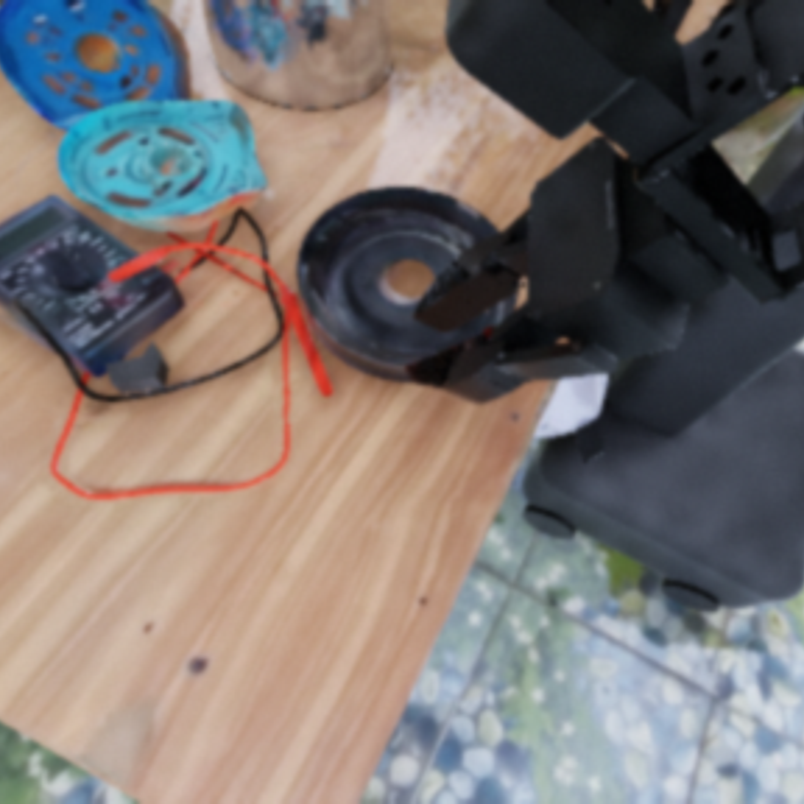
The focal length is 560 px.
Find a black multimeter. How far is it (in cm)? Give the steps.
Pixel: (57, 241)
Edges: (20, 331), (95, 223)
Size in the image = sqrt((95 - 20)**2 + (331 - 223)**2) = 131 px
Physical size ~ 8.6 cm
Depth = focal length * physical size / size in the image = 560 * 8.6 / 131 = 36.8 cm
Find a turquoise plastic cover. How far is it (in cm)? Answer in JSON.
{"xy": [210, 146], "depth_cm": 42.5}
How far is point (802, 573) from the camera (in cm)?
85.1
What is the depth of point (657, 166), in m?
0.178
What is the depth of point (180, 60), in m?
0.454
